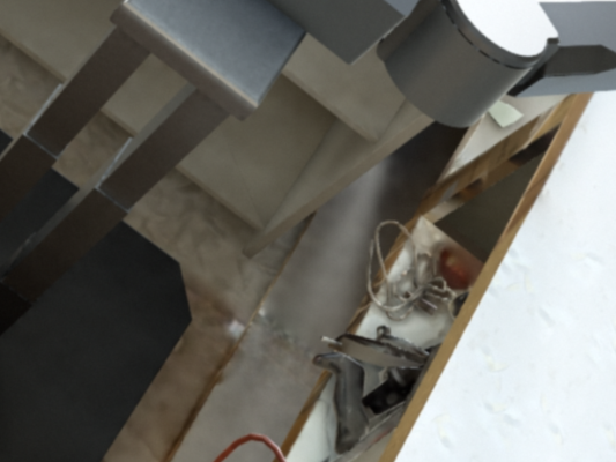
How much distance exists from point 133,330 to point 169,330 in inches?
2.15

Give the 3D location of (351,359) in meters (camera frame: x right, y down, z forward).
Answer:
(0.054, 0.158, 2.477)

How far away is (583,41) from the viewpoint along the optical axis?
6.448 feet

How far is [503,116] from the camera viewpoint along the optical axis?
107.45 inches

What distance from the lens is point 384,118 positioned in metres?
2.88

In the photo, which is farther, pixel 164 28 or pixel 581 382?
pixel 581 382

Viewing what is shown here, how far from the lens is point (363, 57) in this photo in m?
2.90

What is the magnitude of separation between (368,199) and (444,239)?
71.7 centimetres

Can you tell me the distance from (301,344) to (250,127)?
363mm

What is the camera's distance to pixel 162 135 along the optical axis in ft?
6.54

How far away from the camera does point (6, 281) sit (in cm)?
243.1

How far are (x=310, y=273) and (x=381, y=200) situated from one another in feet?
0.64

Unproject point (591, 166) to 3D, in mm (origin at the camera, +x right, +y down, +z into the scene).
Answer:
(316, -72, 2251)

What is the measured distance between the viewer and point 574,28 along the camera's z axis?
1966 mm

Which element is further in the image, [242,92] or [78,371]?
[78,371]

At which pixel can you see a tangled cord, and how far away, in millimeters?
[424,289], 2576 millimeters

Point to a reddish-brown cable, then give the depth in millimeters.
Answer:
(244, 439), 2049 millimeters

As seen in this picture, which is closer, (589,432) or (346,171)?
(589,432)

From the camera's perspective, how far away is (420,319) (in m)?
2.58
